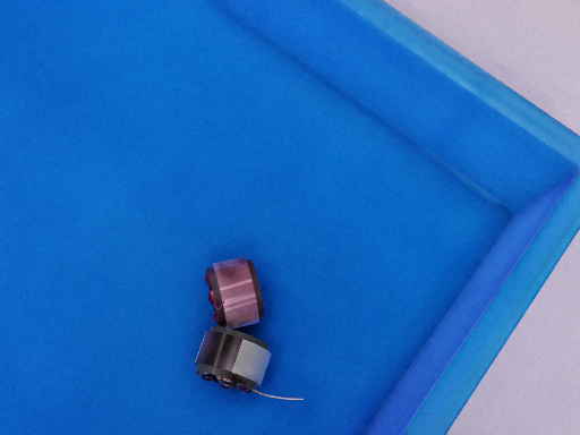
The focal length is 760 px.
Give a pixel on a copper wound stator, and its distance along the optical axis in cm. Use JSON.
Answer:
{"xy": [235, 368], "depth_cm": 37.2}

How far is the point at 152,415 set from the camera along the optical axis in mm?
396

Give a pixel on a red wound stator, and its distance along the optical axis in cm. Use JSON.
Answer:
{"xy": [236, 278], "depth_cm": 38.6}

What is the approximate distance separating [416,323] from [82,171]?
0.683 ft

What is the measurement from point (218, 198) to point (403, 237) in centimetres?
11.0

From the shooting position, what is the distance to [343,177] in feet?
1.472

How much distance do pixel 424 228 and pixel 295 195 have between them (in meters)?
0.078

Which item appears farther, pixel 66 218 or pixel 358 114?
pixel 358 114

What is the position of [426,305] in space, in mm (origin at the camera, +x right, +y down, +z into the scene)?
(77, 49, 428)

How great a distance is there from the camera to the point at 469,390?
0.344 m

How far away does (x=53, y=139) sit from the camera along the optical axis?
440 millimetres

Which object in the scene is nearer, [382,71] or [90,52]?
[382,71]

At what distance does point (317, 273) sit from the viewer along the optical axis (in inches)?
16.87

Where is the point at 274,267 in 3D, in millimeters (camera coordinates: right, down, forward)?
(-9, 28, 427)

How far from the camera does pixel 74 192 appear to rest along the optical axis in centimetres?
43.1

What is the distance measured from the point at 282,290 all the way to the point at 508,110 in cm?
15.4

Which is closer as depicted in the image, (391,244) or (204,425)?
(204,425)

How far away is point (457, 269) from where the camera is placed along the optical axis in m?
0.437

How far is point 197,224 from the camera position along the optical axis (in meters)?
0.431
